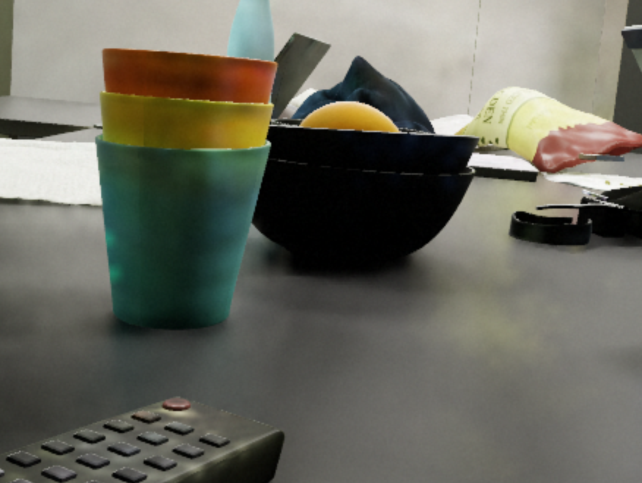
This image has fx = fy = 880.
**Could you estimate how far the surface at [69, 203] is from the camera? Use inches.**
27.1 inches.

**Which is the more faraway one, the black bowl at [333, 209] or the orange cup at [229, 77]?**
The black bowl.

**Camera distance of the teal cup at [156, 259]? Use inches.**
15.3 inches.

